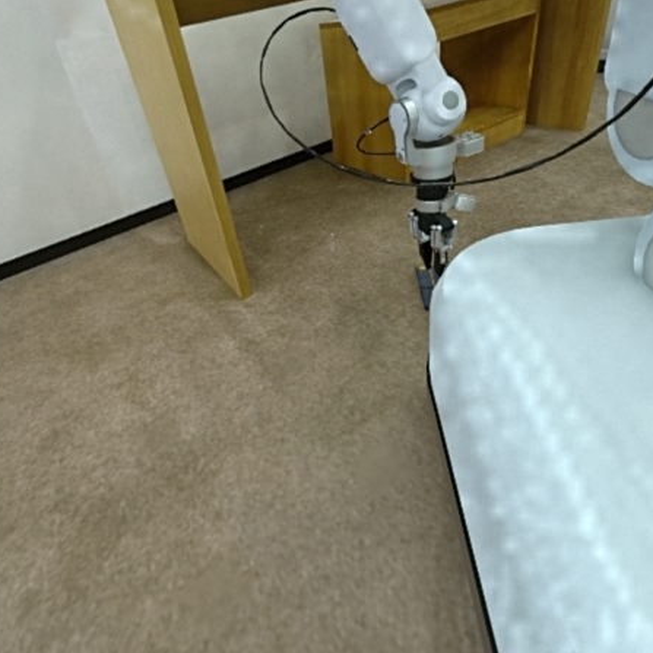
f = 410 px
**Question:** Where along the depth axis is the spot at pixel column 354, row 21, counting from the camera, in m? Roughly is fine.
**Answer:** ~0.53 metres

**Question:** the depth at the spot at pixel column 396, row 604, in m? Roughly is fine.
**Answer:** ~0.53 metres

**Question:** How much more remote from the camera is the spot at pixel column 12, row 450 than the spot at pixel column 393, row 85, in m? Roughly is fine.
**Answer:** ~0.12 metres

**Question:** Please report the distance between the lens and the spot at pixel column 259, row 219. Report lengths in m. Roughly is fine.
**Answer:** ~1.24 metres

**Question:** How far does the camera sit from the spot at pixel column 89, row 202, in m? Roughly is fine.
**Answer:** ~1.18 metres

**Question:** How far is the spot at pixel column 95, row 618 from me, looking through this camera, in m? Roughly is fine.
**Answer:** ~0.53 metres

